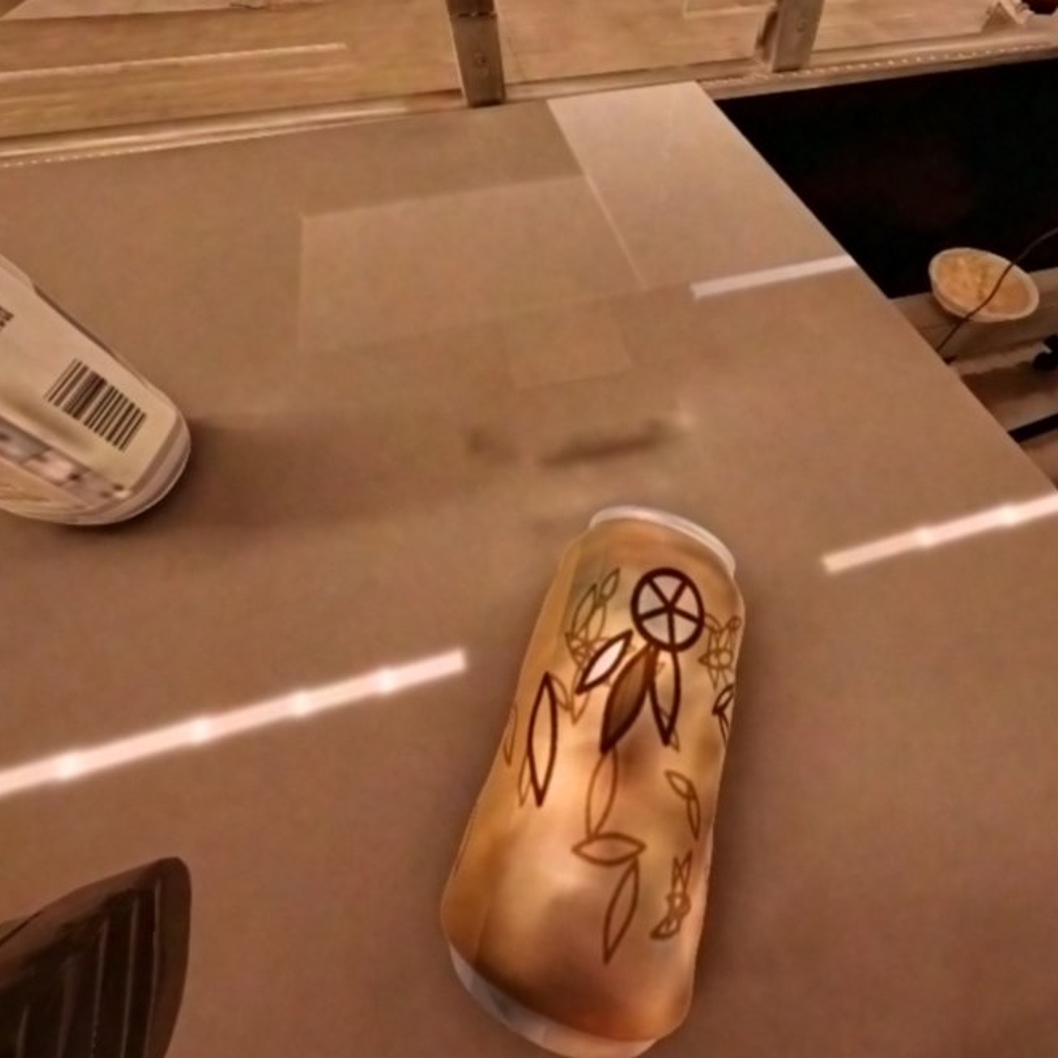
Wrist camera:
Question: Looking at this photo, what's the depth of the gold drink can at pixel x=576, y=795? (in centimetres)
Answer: 11.0 centimetres

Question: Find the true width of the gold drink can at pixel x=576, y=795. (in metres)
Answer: 0.057 metres

